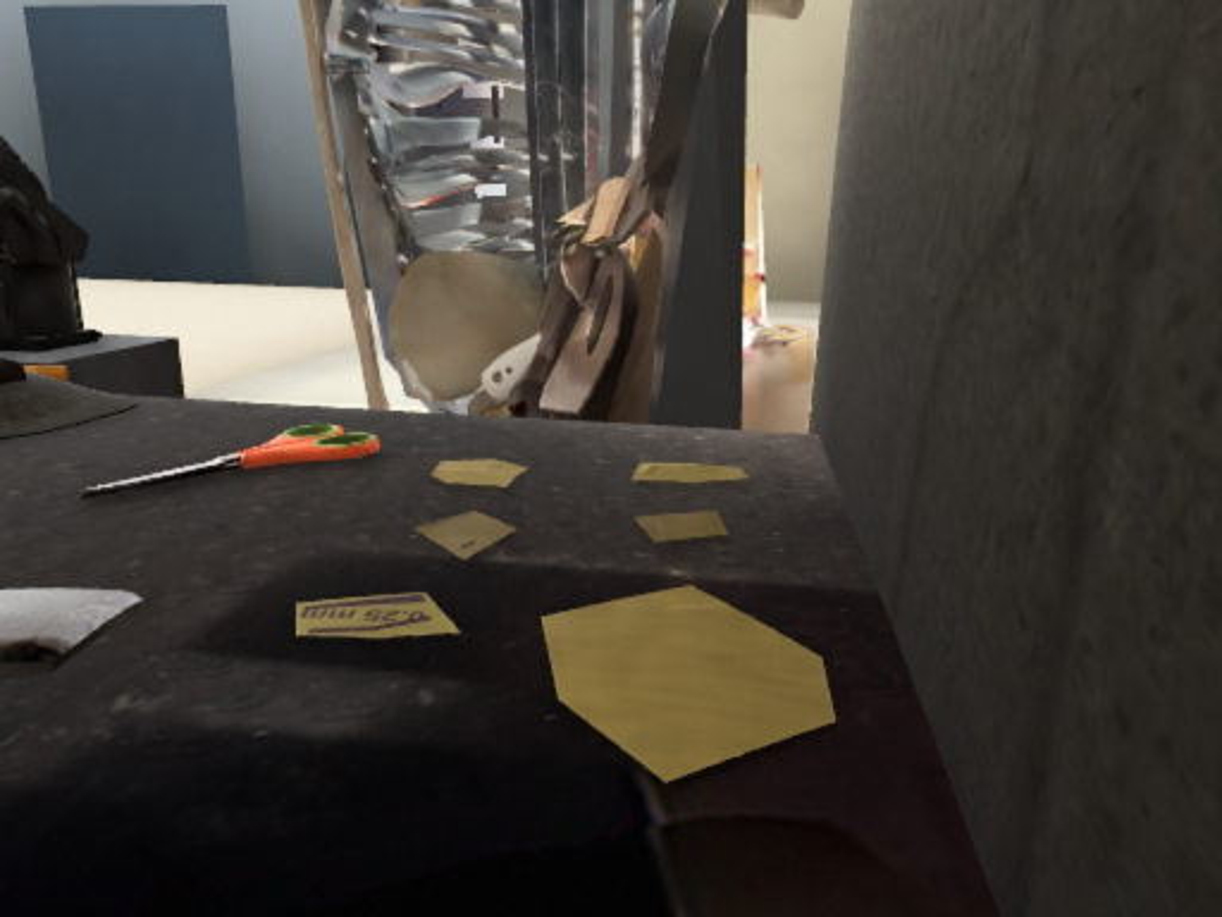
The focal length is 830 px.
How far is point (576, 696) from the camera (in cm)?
17.9
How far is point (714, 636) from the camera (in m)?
0.206
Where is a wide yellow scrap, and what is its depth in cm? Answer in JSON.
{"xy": [717, 688], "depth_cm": 18.2}
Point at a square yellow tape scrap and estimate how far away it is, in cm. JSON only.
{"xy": [712, 528], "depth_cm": 28.1}
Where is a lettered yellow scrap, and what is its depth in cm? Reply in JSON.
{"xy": [347, 619], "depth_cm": 21.1}
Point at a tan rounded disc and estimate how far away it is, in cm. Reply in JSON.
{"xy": [483, 311], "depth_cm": 82.3}
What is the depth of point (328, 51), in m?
0.717
